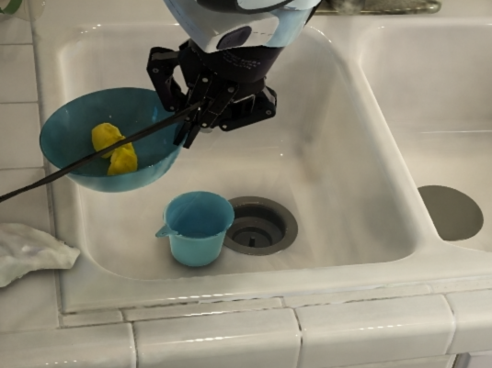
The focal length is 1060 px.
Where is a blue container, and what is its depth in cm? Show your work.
Position in the image: (188, 234)
Edge pixels: (178, 261), (208, 191)
Size in pixels = sqrt((208 - 178)^2 + (261 - 191)^2) = 76 px
Physical size ≈ 9.5 cm
Depth = focal length * physical size / size in pixels = 1060 * 9.5 / 76 = 132.5 cm
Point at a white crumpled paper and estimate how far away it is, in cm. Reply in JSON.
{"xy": [18, 245], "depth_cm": 99.2}
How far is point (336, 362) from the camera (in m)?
1.038
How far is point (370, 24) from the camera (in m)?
1.404
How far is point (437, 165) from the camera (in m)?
1.535
